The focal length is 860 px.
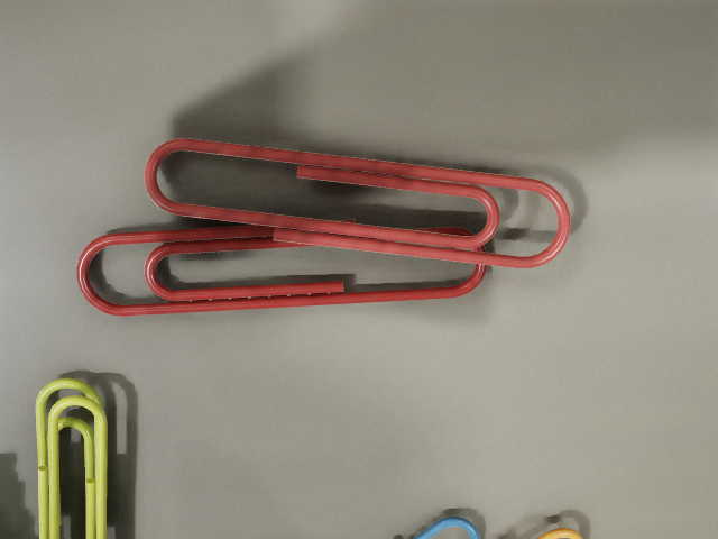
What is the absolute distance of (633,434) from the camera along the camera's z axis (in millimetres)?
112

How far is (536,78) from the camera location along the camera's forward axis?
0.322ft

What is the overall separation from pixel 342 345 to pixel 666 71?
1.98 inches

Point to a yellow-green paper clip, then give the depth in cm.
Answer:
(46, 520), 10.9 cm

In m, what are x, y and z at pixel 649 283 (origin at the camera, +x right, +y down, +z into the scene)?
(0.036, 0.002, 0.106)

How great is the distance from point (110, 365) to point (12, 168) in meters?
0.027

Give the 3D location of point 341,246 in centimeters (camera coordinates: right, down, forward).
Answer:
(-0.2, -0.3, 9.8)

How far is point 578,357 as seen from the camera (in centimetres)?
10.8

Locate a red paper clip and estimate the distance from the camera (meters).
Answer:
(173, 293), 0.103 meters

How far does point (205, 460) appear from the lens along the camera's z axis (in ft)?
0.369

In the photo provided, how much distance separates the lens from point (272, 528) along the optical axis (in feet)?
0.379

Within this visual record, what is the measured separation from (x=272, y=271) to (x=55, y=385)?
0.031 metres

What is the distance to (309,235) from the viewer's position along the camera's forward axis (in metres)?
0.098

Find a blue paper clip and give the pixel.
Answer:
(457,520)

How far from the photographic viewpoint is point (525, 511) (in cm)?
11.5

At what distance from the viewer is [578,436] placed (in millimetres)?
112
